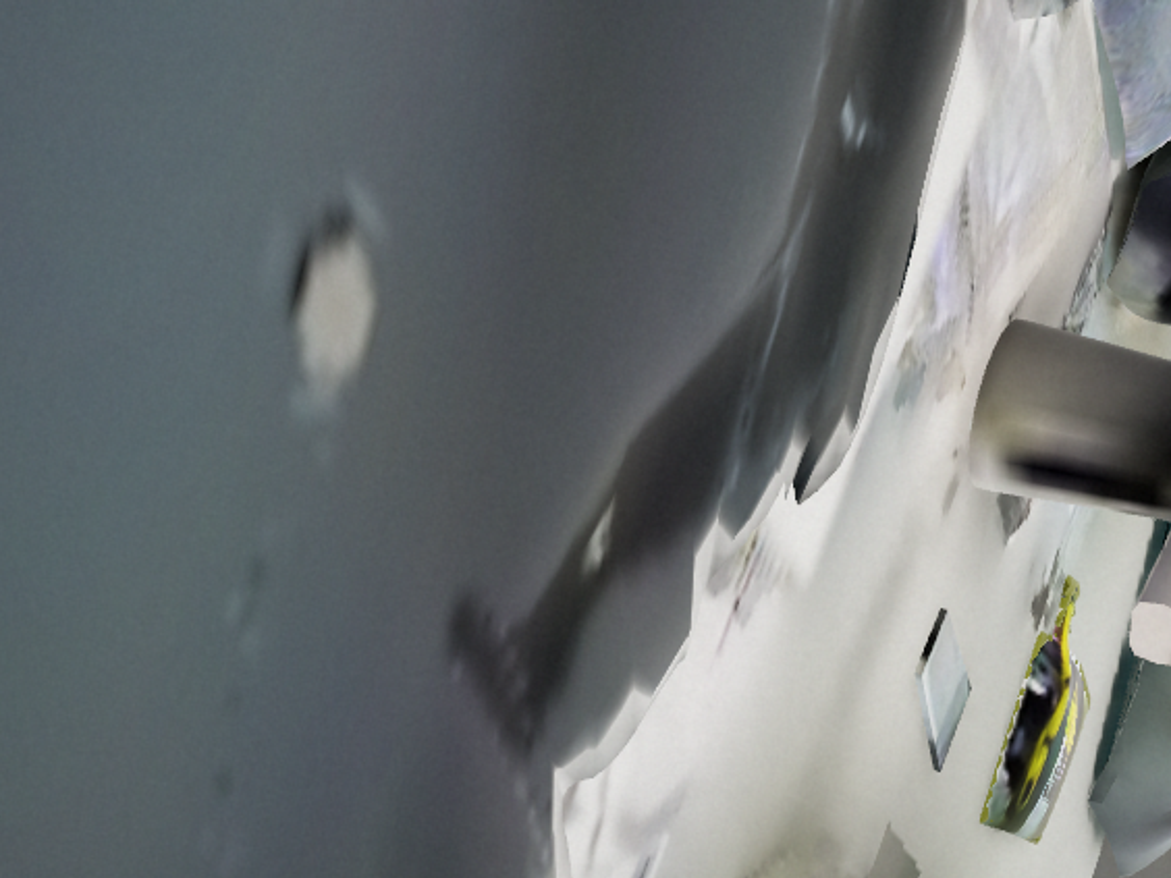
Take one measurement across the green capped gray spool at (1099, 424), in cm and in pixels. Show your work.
True size ≈ 5.7 cm
Edge pixels: (1077, 504), (1121, 346)
Apparent size = √((1121 - 1077)² + (504 - 346)²) = 164 px
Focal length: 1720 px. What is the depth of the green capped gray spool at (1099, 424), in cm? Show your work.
Depth = focal length × true size / apparent size = 1720 × 5.7 / 164 = 59.8 cm
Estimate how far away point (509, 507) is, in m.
0.273
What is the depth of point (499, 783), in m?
0.297
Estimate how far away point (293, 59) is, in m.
0.199
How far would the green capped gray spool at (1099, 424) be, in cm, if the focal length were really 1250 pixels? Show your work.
Depth = focal length × true size / apparent size = 1250 × 5.7 / 164 = 43.4 cm
